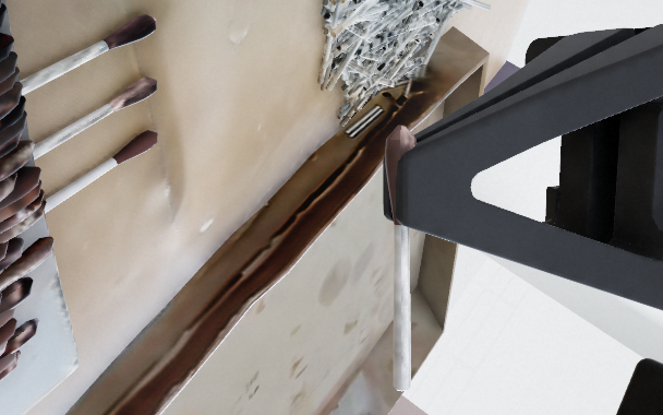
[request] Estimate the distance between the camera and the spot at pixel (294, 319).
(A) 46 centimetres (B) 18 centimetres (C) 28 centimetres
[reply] (A)
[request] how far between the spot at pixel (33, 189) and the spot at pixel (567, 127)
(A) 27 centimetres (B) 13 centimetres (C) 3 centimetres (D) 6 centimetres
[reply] (B)
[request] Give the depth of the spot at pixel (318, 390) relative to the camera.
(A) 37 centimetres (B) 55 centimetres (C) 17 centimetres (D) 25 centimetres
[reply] (B)
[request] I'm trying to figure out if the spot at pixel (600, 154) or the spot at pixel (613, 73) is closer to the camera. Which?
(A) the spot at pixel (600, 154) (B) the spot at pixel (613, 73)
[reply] (B)
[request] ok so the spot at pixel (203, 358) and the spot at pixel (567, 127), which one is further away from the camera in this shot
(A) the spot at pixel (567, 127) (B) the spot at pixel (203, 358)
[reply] (B)
